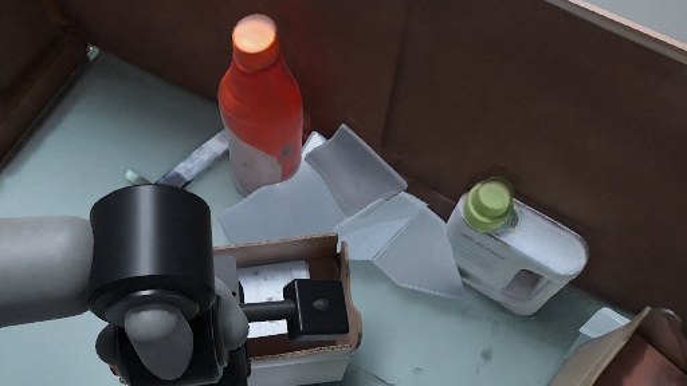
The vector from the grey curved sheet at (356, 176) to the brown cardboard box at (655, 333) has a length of 35.7 cm.
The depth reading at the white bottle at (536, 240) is 72.3 cm.
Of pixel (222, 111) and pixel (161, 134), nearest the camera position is pixel (222, 111).
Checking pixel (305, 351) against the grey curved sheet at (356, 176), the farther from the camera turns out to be the grey curved sheet at (356, 176).
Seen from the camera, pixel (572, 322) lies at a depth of 84.5 cm.
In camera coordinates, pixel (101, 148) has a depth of 90.9 cm.
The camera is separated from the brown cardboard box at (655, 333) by 68.3 cm.
